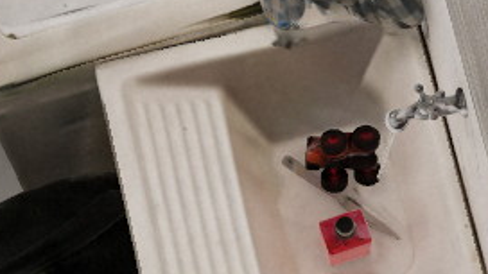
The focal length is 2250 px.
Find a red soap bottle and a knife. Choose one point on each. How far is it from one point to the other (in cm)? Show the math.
Red soap bottle: at (350, 251), depth ≈ 315.3 cm
Knife: at (298, 169), depth ≈ 327.1 cm
Difference across the image ≈ 12.8 cm
Depth difference = 327.1 − 315.3 = 11.8 cm
Straight-line distance = √(difference across the image² + depth difference²) = √(12.8² + 11.8²) = 17.4 cm
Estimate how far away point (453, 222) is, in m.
2.983
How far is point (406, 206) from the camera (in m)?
3.239
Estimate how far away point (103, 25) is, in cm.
306.2
